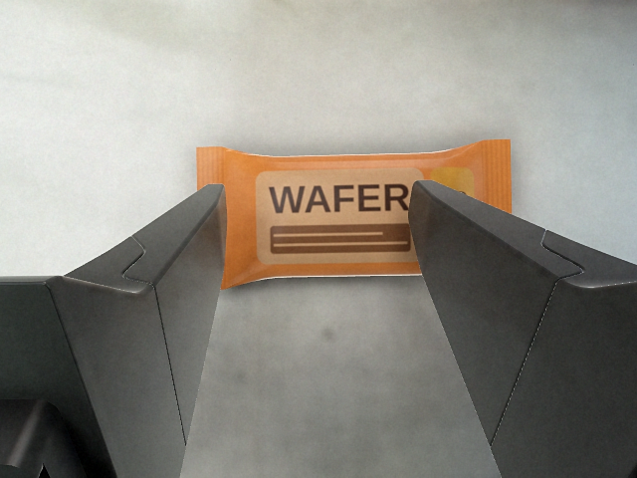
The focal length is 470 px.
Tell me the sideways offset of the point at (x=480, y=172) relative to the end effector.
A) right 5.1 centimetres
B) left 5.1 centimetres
A) right 5.1 centimetres
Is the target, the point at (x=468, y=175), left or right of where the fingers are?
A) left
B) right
B) right
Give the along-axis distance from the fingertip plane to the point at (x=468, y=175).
2.5 centimetres
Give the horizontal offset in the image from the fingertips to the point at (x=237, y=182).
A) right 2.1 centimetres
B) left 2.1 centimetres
B) left 2.1 centimetres
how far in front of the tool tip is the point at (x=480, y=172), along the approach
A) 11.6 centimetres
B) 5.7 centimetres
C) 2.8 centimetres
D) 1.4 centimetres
C) 2.8 centimetres
